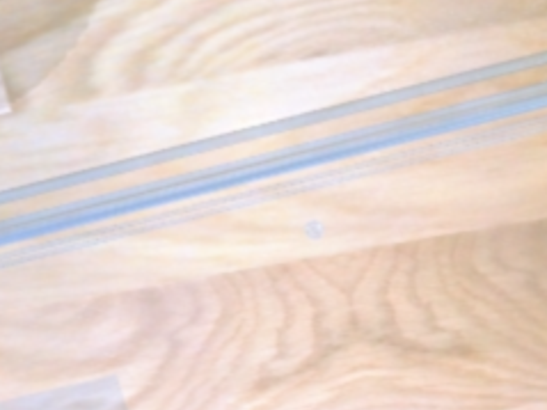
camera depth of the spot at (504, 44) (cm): 26.7
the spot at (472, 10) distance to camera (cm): 26.7
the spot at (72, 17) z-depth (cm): 27.8
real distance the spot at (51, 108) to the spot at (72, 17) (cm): 2.4
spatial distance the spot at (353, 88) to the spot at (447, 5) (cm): 3.1
